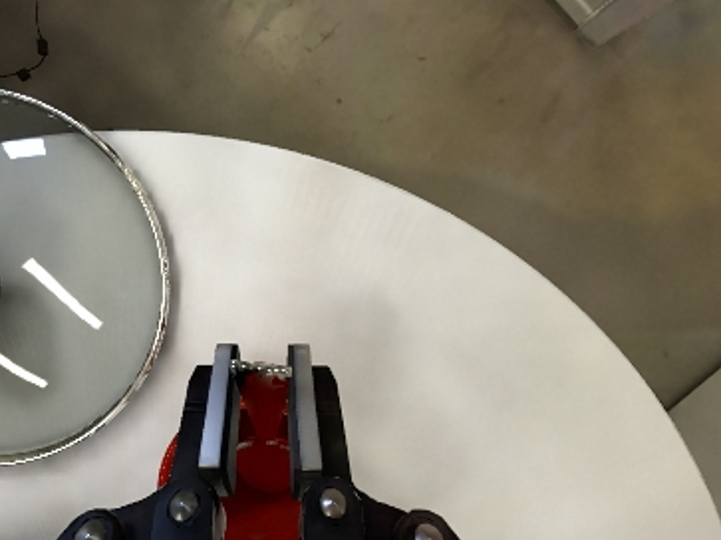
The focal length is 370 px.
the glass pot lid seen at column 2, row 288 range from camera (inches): 6.8
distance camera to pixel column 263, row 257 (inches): 9.5
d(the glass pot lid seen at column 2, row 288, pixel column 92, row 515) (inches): 7.6
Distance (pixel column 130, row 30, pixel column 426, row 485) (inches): 43.9
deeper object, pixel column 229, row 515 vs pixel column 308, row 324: pixel column 308, row 324
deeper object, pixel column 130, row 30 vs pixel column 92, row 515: pixel column 130, row 30
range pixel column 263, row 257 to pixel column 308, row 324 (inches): 2.2
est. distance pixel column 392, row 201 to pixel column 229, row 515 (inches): 8.5
